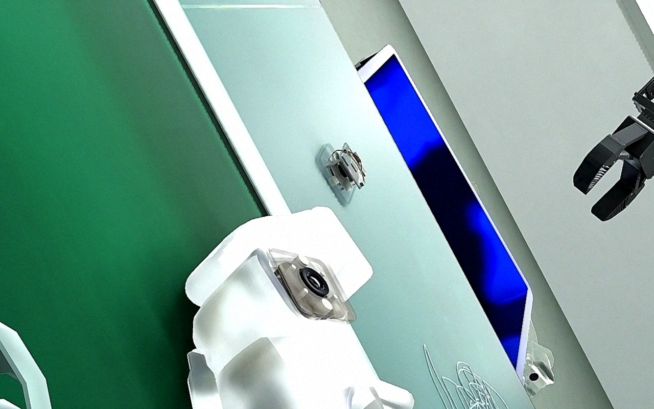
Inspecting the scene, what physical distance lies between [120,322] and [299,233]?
147 millimetres

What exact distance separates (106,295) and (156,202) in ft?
0.365

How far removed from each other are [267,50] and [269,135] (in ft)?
0.415

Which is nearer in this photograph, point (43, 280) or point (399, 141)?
point (43, 280)

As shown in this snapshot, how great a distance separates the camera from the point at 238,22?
97.9cm

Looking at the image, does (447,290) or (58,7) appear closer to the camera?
(58,7)

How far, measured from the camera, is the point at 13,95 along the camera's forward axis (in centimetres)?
61.3

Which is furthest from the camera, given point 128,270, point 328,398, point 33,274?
point 128,270

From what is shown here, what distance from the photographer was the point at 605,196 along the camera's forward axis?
151.6cm

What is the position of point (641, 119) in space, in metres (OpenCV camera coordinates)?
(0.428, -0.115, 1.455)

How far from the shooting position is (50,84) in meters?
0.654

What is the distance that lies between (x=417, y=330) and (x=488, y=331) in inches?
9.11

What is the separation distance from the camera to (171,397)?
61.4 cm

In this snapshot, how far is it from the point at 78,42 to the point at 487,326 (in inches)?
26.76

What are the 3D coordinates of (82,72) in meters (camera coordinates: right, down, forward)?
(-0.159, -0.086, 0.693)

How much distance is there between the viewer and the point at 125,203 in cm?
66.6

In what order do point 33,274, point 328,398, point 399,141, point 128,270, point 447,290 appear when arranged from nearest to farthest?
point 33,274, point 328,398, point 128,270, point 447,290, point 399,141

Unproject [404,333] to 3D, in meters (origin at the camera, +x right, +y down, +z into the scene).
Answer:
(0.072, 0.119, 0.988)

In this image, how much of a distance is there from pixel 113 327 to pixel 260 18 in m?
0.510

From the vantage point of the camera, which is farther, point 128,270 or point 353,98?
point 353,98

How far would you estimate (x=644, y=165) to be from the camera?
1446 mm

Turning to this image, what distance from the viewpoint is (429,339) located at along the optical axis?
3.416 ft

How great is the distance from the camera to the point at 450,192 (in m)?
1.695
